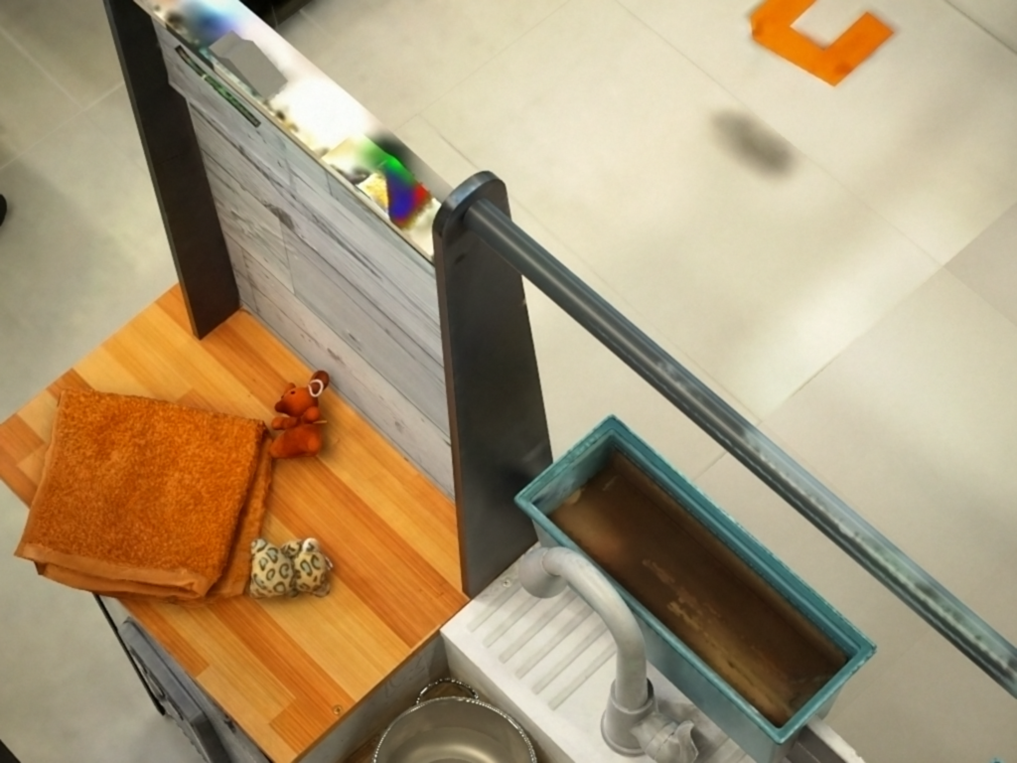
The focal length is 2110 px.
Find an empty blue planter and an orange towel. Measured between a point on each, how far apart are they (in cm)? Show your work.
Empty blue planter: pixel (653, 537), depth: about 155.2 cm
Orange towel: pixel (129, 518), depth: about 170.2 cm
Offset in the image plane: about 41.4 cm
Depth offset = 170.2 - 155.2 = 15.0 cm
Distance = sqrt(offset in the image plane^2 + depth offset^2) = sqrt(41.4^2 + 15.0^2) = 44.0 cm
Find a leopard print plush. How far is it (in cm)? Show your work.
Pixel: (288, 580)
Opposite edges: (290, 597), (291, 539)
Size in the image = sqrt((291 - 290)^2 + (597 - 539)^2) = 58 px
Real size: about 4.6 cm
Depth = focal length * real size / size in the image = 2110 * 4.6 / 58 = 167.3 cm
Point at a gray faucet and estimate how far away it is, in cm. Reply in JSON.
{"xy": [649, 731], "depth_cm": 155.1}
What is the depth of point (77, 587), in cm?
167.4
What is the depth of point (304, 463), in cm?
174.0
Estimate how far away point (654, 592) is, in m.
1.531
